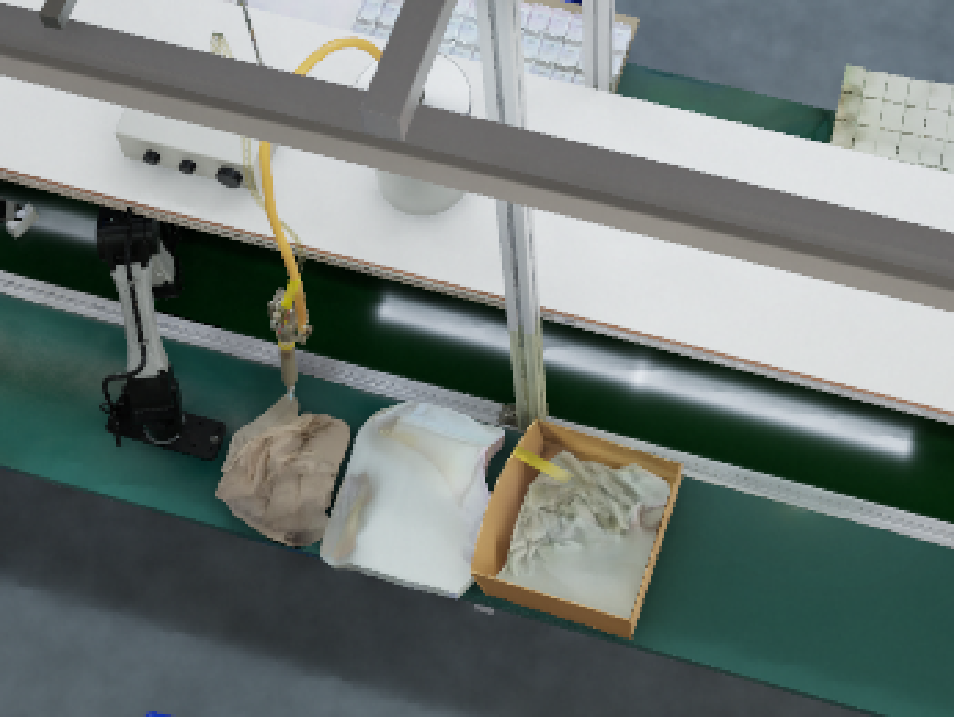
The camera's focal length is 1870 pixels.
Guess how far the white folded cloth at (434, 525) is from the lens. Answer in feet. Round it. Just the number.
10
what depth is the beige cloth rag at (299, 459) at
Answer in feet. Round it. Just the number.
10
Work out how far the open cardboard carton at (500, 506) is from the camera's viewpoint. Answer in feet. Round it. Just the number.
10
